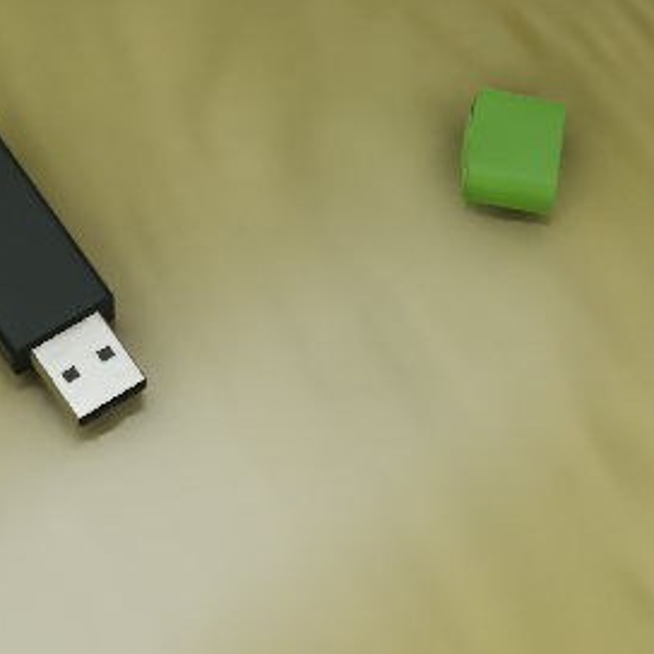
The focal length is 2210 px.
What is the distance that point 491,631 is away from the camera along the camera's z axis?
0.32 metres

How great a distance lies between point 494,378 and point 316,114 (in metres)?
0.05

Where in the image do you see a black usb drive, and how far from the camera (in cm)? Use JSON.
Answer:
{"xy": [70, 316], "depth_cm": 32.6}

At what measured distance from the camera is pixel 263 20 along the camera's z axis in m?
0.36

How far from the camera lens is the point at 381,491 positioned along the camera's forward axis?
0.33 metres

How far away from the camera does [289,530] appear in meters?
0.33

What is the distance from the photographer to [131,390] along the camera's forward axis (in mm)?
328

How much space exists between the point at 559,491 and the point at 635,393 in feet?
0.07

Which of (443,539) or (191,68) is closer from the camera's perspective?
(443,539)

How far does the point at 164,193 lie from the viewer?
34.5 centimetres

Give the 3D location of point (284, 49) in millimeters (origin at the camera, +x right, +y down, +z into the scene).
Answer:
(-7, -44, 357)

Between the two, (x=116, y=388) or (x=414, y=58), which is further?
(x=414, y=58)

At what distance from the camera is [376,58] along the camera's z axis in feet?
1.17

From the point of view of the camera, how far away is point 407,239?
0.35 m

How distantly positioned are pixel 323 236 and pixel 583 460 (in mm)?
53

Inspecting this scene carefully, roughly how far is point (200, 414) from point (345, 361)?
2.4cm

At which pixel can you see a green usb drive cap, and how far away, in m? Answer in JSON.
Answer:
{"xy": [506, 152], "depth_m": 0.344}

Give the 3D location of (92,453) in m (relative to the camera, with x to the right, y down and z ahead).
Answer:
(-0.034, 0.019, 0.329)
